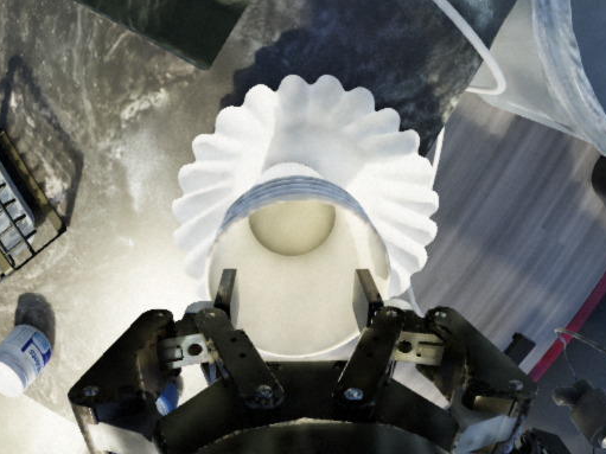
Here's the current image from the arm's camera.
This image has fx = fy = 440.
If I drew a straight line from the surface at (404, 236) to the white cylinder located at (11, 385), how long would it be in centimetres? Reply in plain English. Approximately 36.8cm.
What is the direct line distance between the surface at (421, 174) and the surface at (272, 346) in centimetres? Reply in plain English. roughly 15.2cm
Checking: how far is the surface at (357, 452) from the surface at (263, 387) in centimetres? Reply in plain English. It comes to 4.6cm.
From where this photo was taken, how far away is the white cylinder located at (11, 385) in centimetres? Reply in plain English. The depth is 32.2cm.
Estimate depth: the surface at (357, 452). In centimetres, please. Reply in plain English. 7.1cm.
Determine whether the surface at (404, 236) is located at a distance greater than 20cm from the camera. (Y/N) Y
